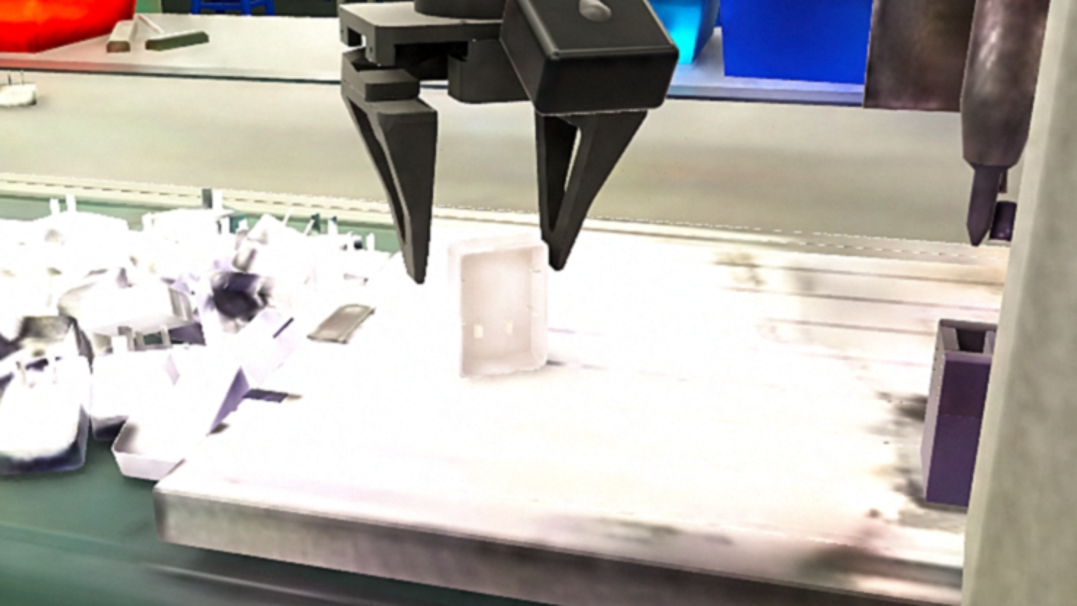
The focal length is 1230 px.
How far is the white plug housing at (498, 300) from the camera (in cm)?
49.9
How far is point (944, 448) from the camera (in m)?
0.384
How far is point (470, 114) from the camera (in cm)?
114.0
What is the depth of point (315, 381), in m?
0.490
